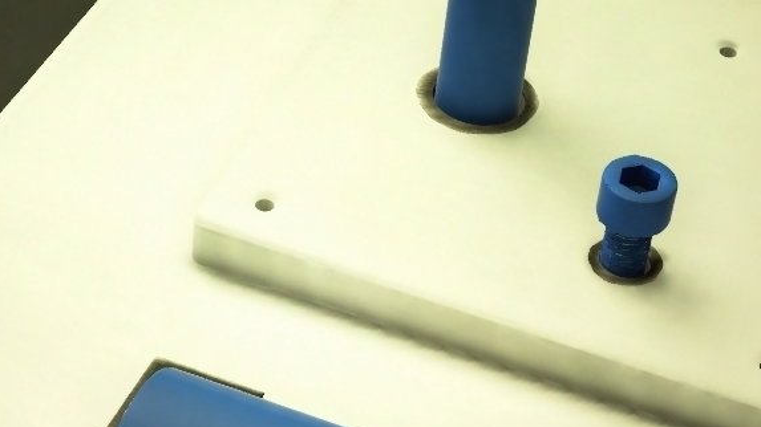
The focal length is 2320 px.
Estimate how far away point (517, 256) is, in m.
0.395
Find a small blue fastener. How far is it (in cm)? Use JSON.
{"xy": [623, 194], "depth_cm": 38.0}
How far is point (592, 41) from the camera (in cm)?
44.2
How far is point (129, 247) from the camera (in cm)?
40.5
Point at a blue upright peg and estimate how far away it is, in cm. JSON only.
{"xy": [474, 82], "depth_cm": 41.6}
